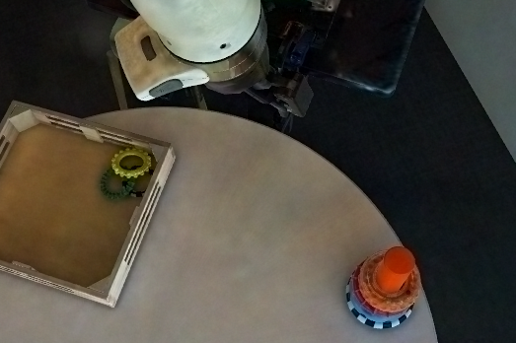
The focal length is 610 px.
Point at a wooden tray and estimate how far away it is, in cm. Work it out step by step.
Position in the image: (30, 199)
Edges: (29, 279), (82, 119)
Size in the image = sqrt((82 - 29)^2 + (279 - 119)^2) = 169 px
Physical size ≈ 28.8 cm
Depth = focal length * physical size / size in the image = 610 * 28.8 / 169 = 104.0 cm
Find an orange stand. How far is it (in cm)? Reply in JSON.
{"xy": [387, 278], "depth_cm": 81.0}
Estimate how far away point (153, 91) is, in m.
0.52
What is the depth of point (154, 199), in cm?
103.2
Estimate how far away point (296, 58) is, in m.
1.07
